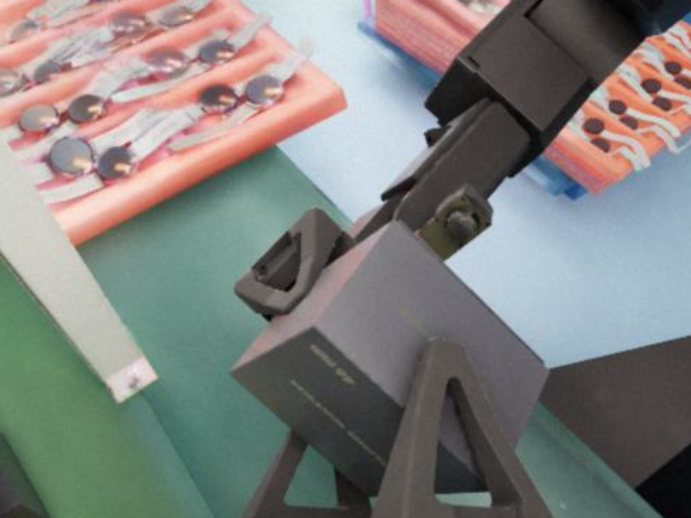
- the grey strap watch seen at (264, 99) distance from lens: 29.2 inches
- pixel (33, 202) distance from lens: 15.7 inches
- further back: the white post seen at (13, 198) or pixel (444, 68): pixel (444, 68)
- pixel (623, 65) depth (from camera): 58.2 inches
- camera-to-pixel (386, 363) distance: 9.3 inches
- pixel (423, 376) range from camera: 9.1 inches
